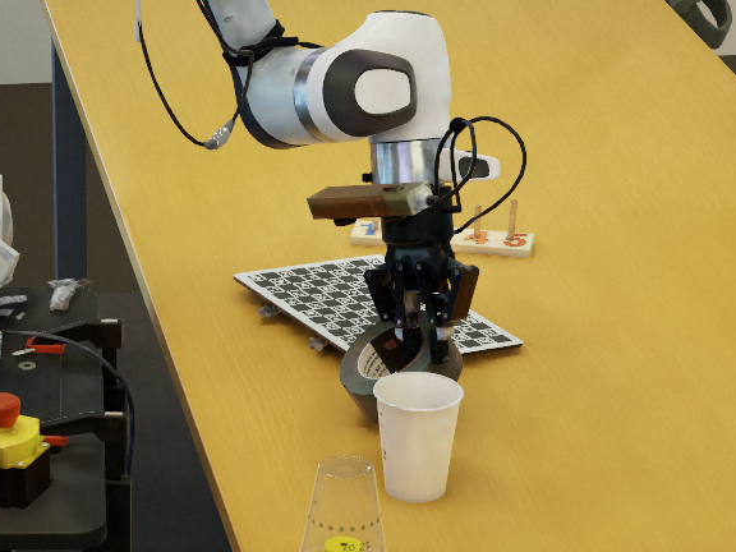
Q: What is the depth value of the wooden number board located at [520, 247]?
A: about 3.69 meters
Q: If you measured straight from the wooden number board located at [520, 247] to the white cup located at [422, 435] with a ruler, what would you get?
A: about 0.68 meters
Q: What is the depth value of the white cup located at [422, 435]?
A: about 3.05 meters
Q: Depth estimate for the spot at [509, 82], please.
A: about 4.28 meters
